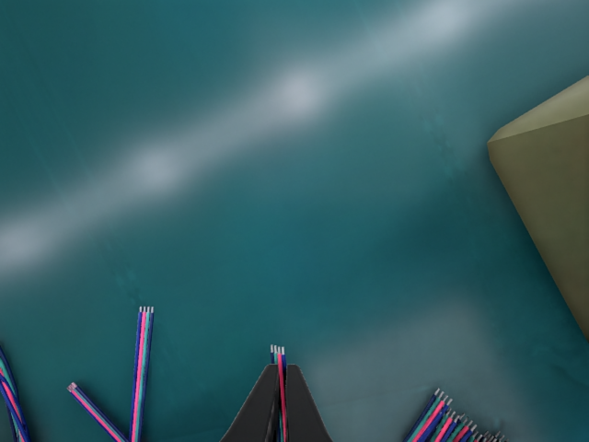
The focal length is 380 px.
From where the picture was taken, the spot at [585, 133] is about 3 inches away.
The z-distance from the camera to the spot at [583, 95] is 4 inches.
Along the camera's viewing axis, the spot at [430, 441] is 5 inches out.
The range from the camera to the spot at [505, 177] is 5 inches.
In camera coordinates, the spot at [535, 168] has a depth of 4 inches.
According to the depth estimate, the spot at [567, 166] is 4 inches from the camera.
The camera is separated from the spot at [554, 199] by 4 inches.
